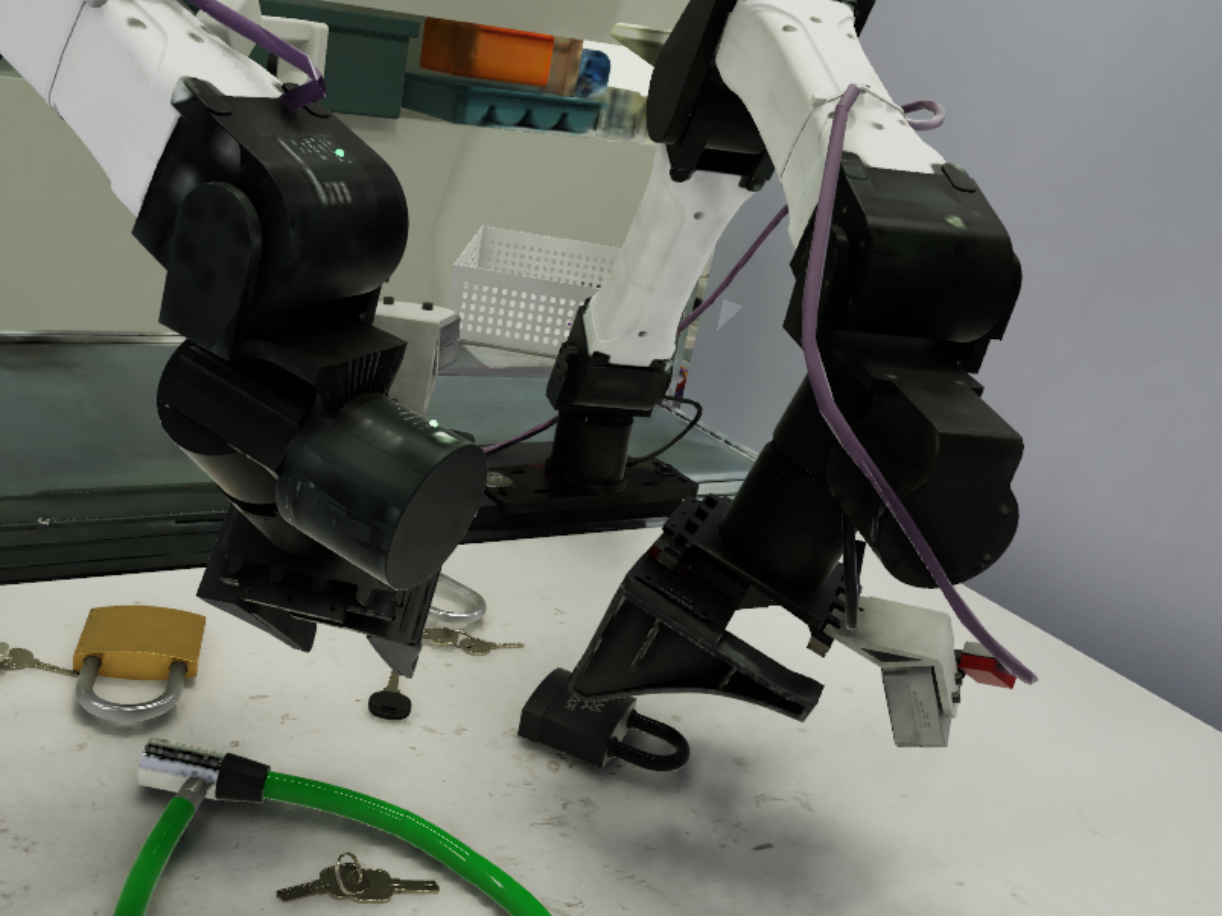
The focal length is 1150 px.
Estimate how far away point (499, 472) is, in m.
0.968
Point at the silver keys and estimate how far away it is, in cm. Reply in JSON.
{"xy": [341, 877], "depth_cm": 51.9}
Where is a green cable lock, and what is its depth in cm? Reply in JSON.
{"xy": [241, 773], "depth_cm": 55.1}
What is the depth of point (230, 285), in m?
0.376
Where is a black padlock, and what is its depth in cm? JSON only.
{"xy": [598, 720], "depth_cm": 63.2}
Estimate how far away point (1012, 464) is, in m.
0.449
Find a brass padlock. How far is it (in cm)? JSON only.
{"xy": [163, 636], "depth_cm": 66.0}
